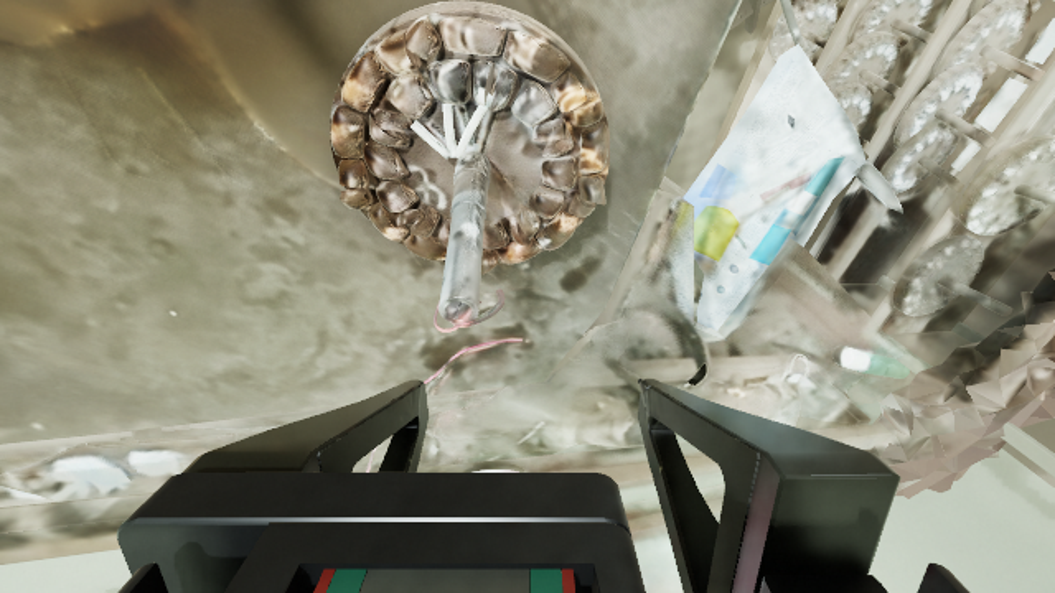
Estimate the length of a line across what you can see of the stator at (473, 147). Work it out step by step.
Real span: about 13.8 cm
Edge pixels: (383, 26), (550, 250)
Span in pixels = sqrt((550 - 383)^2 + (250 - 26)^2) = 279 px
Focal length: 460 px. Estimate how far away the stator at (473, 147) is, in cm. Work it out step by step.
Depth = focal length * real span / span in pixels = 460 * 13.8 / 279 = 22.8 cm
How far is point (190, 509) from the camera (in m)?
0.061
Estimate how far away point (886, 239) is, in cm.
89.3
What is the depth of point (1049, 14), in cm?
70.3
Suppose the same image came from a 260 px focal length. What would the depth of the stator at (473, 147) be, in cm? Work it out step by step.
Depth = focal length * real span / span in pixels = 260 * 13.8 / 279 = 12.9 cm
